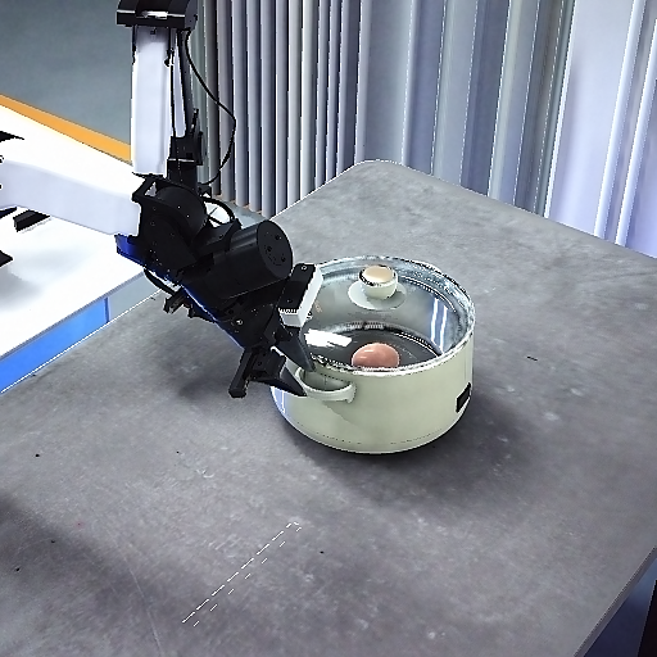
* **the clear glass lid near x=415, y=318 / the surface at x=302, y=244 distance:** 1.5 feet.
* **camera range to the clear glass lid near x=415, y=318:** 4.8 feet.
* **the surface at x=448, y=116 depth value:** 9.4 feet.
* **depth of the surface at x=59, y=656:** 4.1 feet.
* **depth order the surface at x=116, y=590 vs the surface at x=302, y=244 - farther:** The surface at x=302, y=244.
